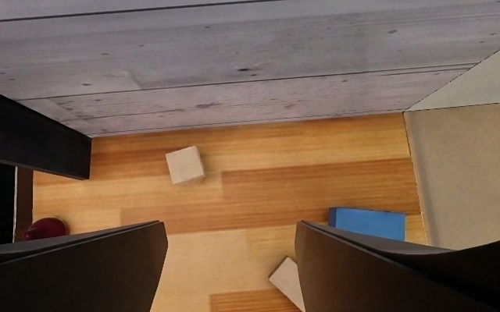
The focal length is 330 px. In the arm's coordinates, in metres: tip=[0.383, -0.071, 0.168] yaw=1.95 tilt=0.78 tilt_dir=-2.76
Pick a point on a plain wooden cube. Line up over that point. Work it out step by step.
Plain wooden cube: at (187, 166)
Where the gripper would land: (242, 217)
Error right in the picture ≈ -0.050 m
Error up in the picture ≈ 0.046 m
Picture right, in the arm's axes = (cos(yaw), sin(yaw)) = (cos(1.95), sin(1.95)) = (-0.370, 0.929)
Picture up, in the arm's axes = (-sin(yaw), cos(yaw)) = (-0.929, -0.370)
Move = error right × picture right + error up × picture up = -0.050 × (-0.370, 0.929) + 0.046 × (-0.929, -0.370) = (-0.024, -0.063) m
Target = tip + move = (0.383, -0.071) + (-0.024, -0.063) = (0.359, -0.134) m
Length of the move = √((-0.024)² + (-0.063)²) = 0.067 m
Lined up before moving (within 0.02 m)? 0.067 ≥ 0.02, so no
